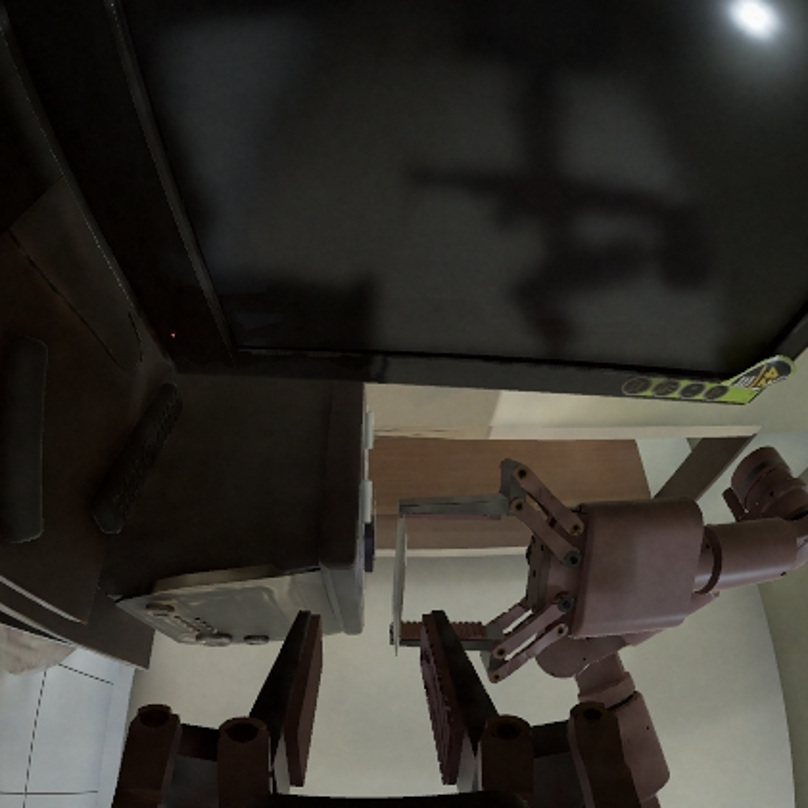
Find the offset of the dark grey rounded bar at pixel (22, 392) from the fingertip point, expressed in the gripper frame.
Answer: Move 226 mm to the left, 78 mm up and 115 mm forward.
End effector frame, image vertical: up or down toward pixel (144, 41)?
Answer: Shift up, then it points at pixel (144, 41).
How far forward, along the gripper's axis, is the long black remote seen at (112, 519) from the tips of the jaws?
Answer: Roughly 220 mm ahead of the tips.
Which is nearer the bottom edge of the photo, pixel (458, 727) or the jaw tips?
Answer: Pixel (458, 727) is closer to the bottom edge than the jaw tips.
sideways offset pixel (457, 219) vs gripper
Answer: Should be 56 mm to the right.
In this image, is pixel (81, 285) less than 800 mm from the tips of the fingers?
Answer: yep
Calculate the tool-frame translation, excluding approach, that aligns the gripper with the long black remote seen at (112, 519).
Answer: In the end effector's frame, pointing the fingers straight at the long black remote seen at (112, 519) calls for a shift of 222 mm to the left and 33 mm down.
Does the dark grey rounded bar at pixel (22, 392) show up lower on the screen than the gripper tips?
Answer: Nope.
